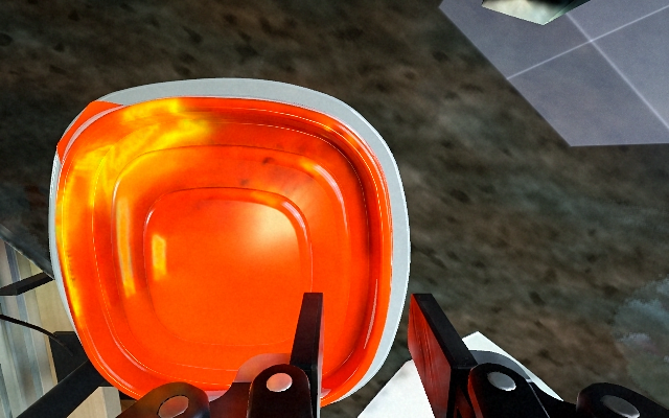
Of the orange lid at (192,194) and the point at (4,57), which do my fingertips lie closer to?
=> The orange lid at (192,194).
In this picture, the point at (501,287) is left of the gripper or right?
=> Right.
Work out how far the gripper fingertips are from the point at (400,83). (in cm)
=> 16.8 cm.
Given the gripper's current pointing direction, how far ahead of the fingertips is the point at (501,287) in cm?
=> 12.3 cm.
